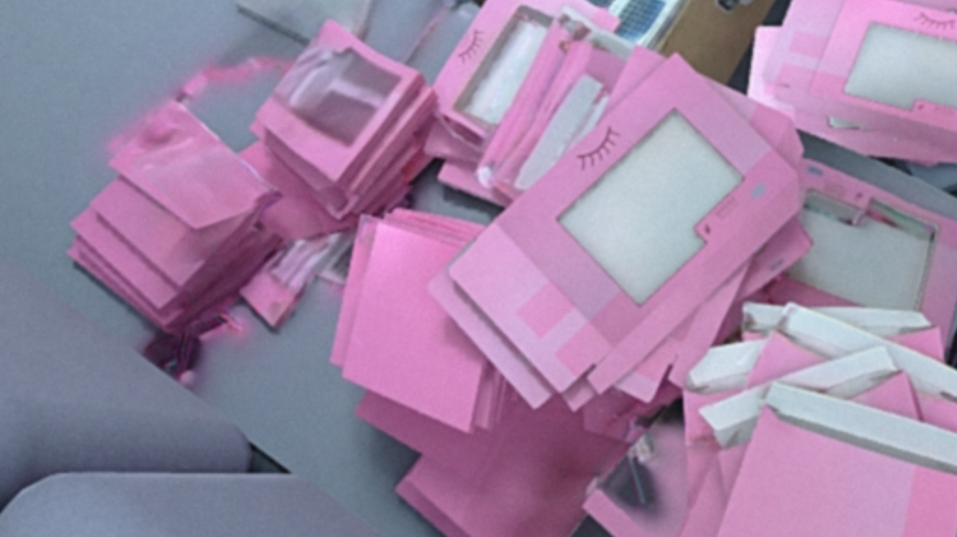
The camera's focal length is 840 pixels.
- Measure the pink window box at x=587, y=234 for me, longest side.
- About 12.0 inches.
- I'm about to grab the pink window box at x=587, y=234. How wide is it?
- About 7.3 inches.
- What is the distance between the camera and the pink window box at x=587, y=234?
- About 31.1 inches.
